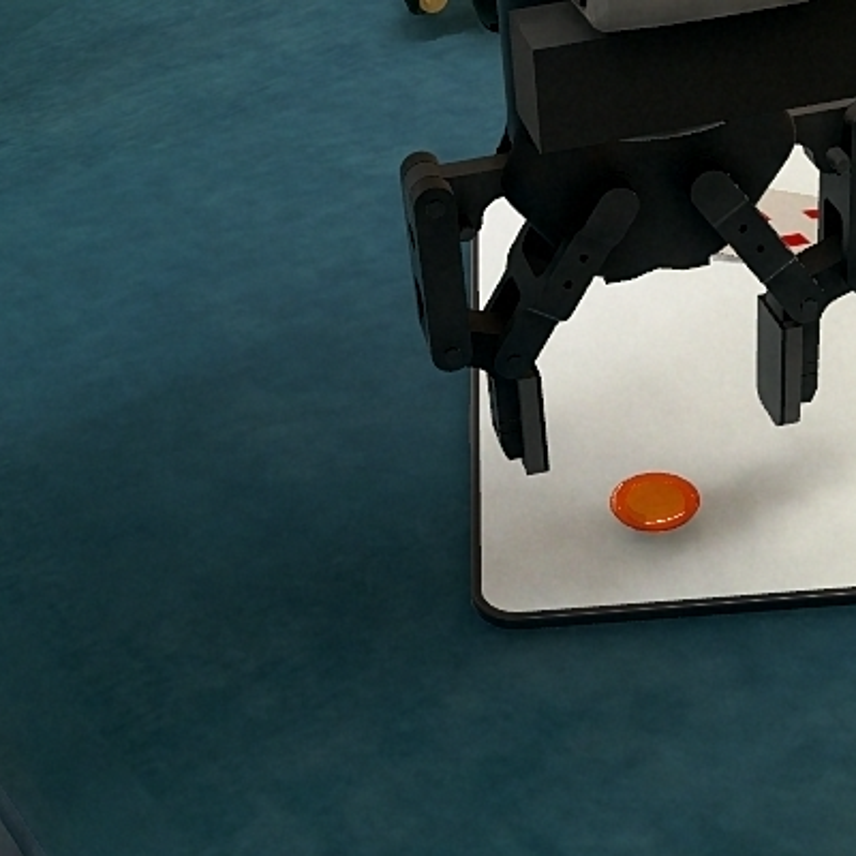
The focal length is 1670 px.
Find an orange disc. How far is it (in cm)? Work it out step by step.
Location: (632, 499)
Opposite edges: (610, 502), (699, 502)
Size in pixels = 699 − 610 = 89 px
Real size ≈ 2.8 cm
Depth = focal length × real size ÷ size in pixels = 1670 × 2.8 ÷ 89 = 52.5 cm
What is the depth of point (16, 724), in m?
0.50
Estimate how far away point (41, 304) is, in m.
0.71
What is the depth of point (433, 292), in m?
0.47
